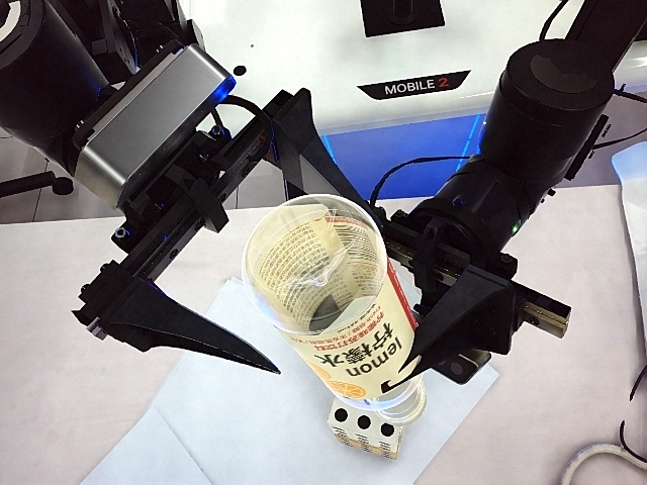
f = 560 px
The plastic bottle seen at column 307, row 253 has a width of sixty millimetres.
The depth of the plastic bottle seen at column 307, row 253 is two hundred forty-three millimetres.
